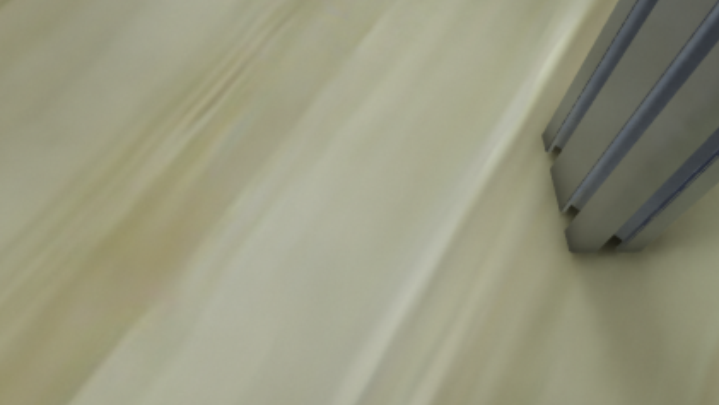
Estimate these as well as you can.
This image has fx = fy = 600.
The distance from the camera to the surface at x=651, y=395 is 0.21 m.
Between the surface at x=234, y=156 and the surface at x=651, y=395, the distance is 0.18 m.
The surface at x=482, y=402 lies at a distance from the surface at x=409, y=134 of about 0.11 m.
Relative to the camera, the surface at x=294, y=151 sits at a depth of 0.25 m.
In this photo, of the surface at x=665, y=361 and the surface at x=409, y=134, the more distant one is the surface at x=409, y=134.
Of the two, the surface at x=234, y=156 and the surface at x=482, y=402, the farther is the surface at x=234, y=156.
